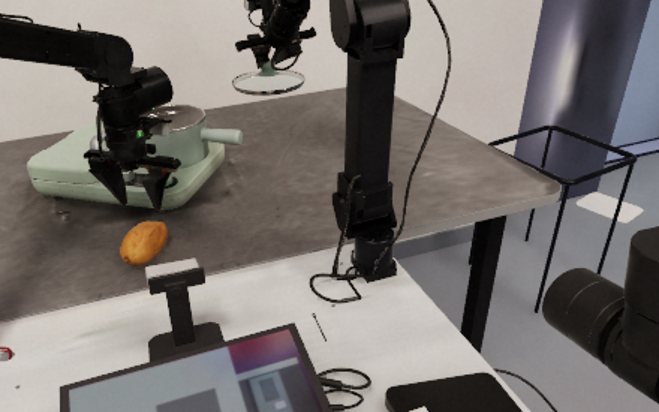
**Question:** The lid near (246, 83) — depth, in inches? Roughly is fine.
**Answer:** 40 in

**Question:** Checking: how far is the brown potato near (131, 250) from my camera right now, in inches? Roughly is fine.
**Answer:** 32 in

**Question:** Estimate how far the brown potato near (131, 250) lies from the lid near (246, 83) in the physical scene. (Unit: inches) Roughly is fine.
**Answer:** 17 in

**Question:** At what distance from the camera does pixel (65, 189) appear, in inches? Roughly is fine.
**Answer:** 38 in

**Question:** Is pixel (189, 156) further back in the scene than pixel (59, 364)?
**Answer:** yes

**Question:** Tell me the distance from the camera to pixel (484, 264). (Unit: inches) Roughly is fine.
**Answer:** 46 in

**Question:** Which lies at a shorter distance from the camera: pixel (406, 77) or pixel (165, 367)?
**Answer:** pixel (165, 367)

